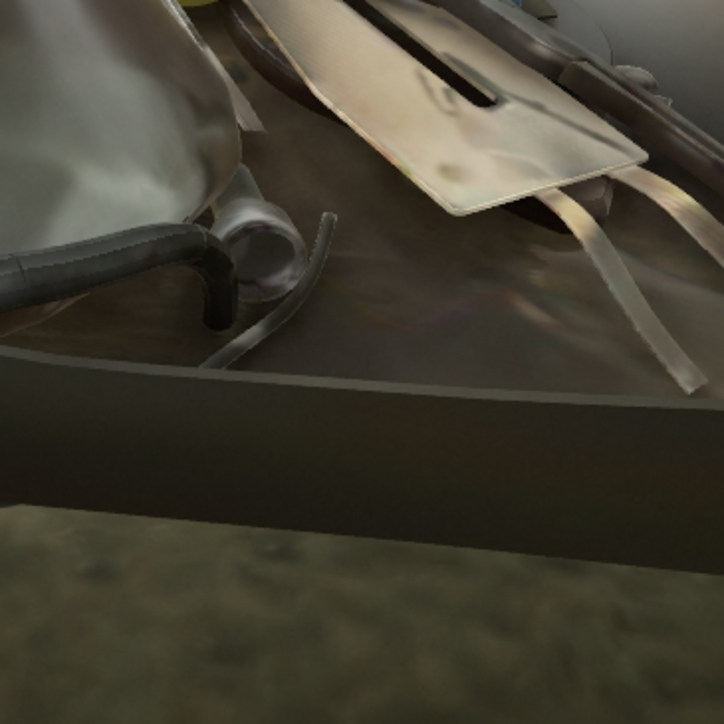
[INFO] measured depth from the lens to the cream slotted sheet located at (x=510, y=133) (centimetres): 15.7
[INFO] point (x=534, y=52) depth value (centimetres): 17.4
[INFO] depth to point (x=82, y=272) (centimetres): 7.7
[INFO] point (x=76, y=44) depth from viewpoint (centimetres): 9.9
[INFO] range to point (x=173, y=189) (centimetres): 9.8
